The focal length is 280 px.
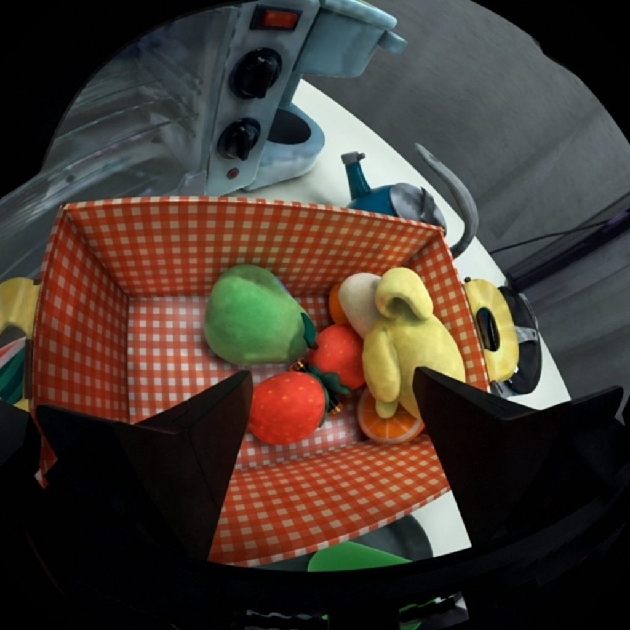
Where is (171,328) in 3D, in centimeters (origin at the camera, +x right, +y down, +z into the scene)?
(-10.5, 1.0, 18.5)

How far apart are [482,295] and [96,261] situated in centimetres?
26.7

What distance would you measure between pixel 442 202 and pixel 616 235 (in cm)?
30.8

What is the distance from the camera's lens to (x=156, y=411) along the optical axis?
0.531 feet

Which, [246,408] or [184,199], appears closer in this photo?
[246,408]

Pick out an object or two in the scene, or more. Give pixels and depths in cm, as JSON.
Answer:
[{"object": "green plush toy", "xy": [241, 311], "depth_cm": 15.7}, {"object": "yellow plush toy", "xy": [394, 305], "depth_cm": 16.2}, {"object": "blue kettle", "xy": [466, 199], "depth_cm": 19.3}, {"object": "strawberry plush toy", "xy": [285, 394], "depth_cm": 15.9}]

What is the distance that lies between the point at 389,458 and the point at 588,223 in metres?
0.919

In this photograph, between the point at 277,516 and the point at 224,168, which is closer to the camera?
the point at 277,516

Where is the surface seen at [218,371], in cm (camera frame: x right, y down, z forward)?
(-7.0, 4.1, 18.9)

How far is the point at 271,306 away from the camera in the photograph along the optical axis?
164mm

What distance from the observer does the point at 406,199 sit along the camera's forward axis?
0.744ft

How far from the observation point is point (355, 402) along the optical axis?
0.727 ft

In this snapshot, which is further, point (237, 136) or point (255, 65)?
point (237, 136)

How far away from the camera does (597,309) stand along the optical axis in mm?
620

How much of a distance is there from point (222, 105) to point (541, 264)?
0.501 meters

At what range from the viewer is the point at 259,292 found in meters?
0.160

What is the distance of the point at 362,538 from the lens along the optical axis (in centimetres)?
18.1

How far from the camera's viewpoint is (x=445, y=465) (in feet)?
0.254
